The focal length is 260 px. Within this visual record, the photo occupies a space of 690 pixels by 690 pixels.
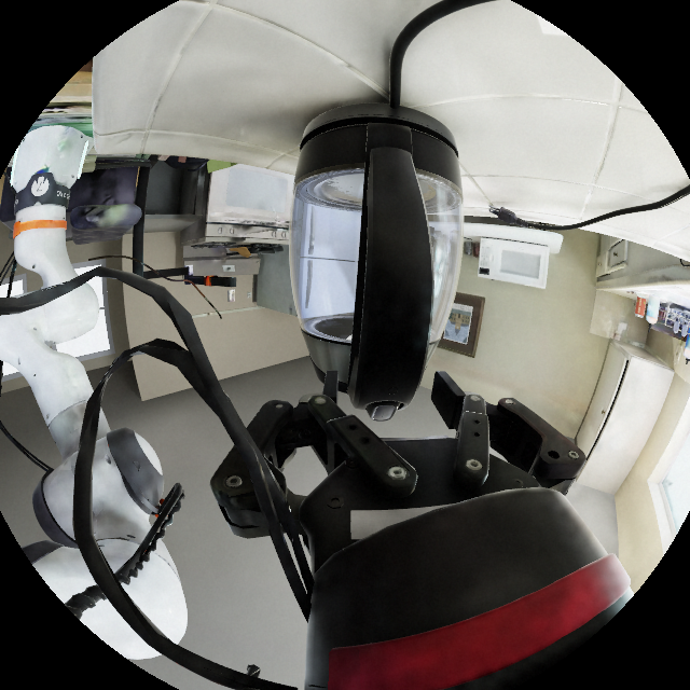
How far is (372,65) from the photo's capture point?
3.59 inches

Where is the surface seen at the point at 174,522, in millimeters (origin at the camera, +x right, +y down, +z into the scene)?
(-874, 907, 931)

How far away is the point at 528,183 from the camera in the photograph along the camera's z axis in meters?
0.22

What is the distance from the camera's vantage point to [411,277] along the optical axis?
0.356ft

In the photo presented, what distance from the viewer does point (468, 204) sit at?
0.37 m

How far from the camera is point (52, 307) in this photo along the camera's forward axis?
238 millimetres

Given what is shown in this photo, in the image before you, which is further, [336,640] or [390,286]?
[390,286]

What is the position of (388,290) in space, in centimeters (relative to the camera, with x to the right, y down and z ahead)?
(1.9, -2.3, 11.0)

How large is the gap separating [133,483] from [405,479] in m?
0.31

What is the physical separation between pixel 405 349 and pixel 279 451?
0.08 m

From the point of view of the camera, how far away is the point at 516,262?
1.52 metres

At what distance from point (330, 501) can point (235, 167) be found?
6.415 ft

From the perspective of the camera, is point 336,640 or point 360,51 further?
point 360,51

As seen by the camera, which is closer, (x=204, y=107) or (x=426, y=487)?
(x=426, y=487)

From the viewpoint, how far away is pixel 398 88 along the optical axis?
107mm

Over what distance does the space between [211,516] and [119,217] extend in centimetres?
135.3

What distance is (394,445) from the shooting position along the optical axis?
0.09 metres

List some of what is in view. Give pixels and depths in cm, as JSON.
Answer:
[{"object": "glass kettle", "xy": [358, 306], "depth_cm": 16.9}, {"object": "white microwave", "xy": [535, 260], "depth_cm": 142.2}, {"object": "black power cord", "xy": [395, 78], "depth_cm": 9.6}]
